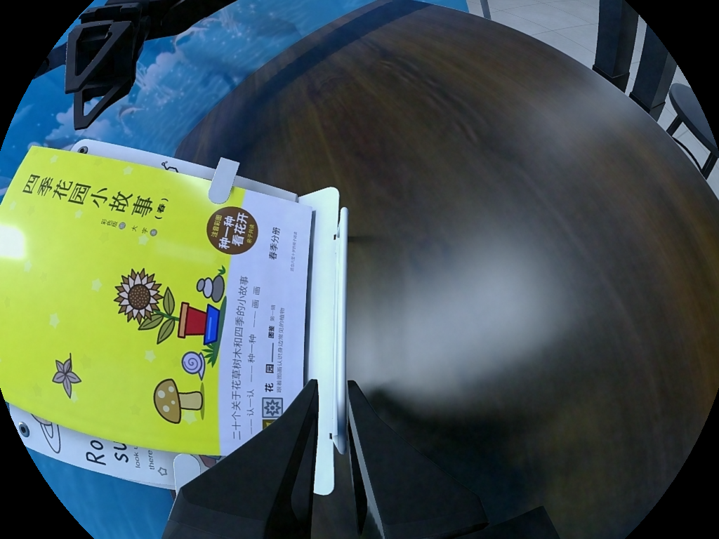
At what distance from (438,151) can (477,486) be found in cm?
19.6

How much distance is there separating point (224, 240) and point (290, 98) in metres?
0.242

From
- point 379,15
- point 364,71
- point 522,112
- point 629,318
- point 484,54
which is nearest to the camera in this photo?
point 629,318

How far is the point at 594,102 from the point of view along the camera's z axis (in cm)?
11.0

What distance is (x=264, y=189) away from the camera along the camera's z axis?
0.177 m

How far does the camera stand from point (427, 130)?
165 millimetres

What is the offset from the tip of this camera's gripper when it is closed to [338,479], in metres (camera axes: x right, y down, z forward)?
(-0.001, 0.070, 0.013)

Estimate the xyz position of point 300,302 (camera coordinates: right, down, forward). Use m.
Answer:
(-0.036, 0.020, 0.153)

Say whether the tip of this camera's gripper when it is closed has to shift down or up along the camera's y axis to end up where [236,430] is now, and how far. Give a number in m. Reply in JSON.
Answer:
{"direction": "down", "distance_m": 0.034}

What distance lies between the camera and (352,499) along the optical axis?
108mm

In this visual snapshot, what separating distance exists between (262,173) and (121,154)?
139 millimetres

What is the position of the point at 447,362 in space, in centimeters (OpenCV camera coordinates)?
(4.3, 4.5, 11.6)

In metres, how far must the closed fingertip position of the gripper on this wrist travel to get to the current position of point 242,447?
0.059

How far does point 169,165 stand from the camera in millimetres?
136

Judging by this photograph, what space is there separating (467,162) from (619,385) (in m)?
0.154

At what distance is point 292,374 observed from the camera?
137 mm

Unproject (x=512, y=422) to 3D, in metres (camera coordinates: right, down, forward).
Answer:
(0.071, 0.072, 0.092)

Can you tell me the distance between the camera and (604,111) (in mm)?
105

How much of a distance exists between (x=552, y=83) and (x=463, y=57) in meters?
0.090

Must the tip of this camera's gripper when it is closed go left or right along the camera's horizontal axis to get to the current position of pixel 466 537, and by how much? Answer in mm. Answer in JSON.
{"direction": "right", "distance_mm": 29}

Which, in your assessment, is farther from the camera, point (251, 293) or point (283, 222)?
point (283, 222)

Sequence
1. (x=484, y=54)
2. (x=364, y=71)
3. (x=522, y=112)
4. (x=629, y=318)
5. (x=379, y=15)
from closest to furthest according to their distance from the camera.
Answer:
(x=629, y=318) → (x=522, y=112) → (x=484, y=54) → (x=364, y=71) → (x=379, y=15)

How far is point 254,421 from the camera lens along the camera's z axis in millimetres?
117

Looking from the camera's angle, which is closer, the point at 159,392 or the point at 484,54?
the point at 159,392

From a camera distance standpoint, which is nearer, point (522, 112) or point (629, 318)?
point (629, 318)

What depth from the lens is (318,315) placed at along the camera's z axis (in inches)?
6.06

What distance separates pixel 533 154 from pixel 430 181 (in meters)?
0.070
